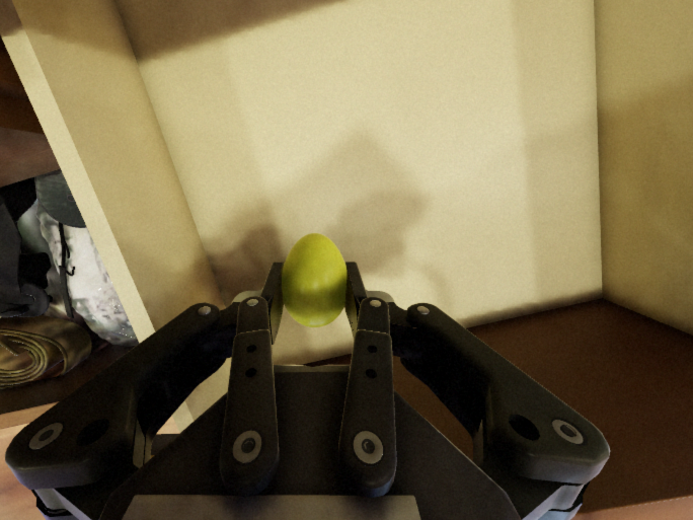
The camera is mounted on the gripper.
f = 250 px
The vertical component of the rolled tan belt located at (2, 348)'s offset from the gripper axis, in the wrist image, is 14.6 cm down.
The rolled tan belt located at (2, 348) lies ahead of the gripper tips, along the gripper axis, by 9.0 cm.
The gap from the gripper tips to the wide black strap located at (4, 260) is around 31.7 cm.
The side of the gripper that the rolled tan belt located at (2, 348) is on is the left.
